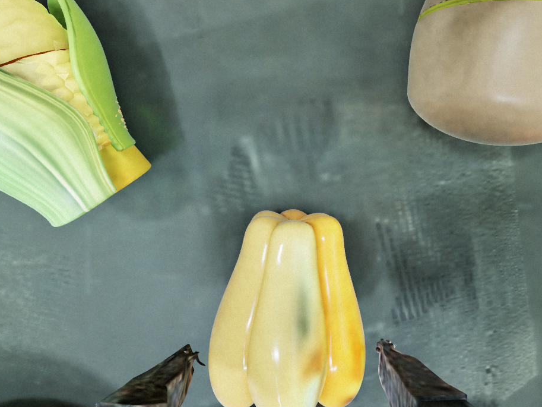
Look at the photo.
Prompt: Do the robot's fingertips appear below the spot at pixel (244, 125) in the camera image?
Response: Yes

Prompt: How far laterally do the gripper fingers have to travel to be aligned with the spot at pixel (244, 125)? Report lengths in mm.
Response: Left: 16 mm

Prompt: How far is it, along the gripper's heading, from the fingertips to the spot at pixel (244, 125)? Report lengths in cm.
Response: 3.8 cm

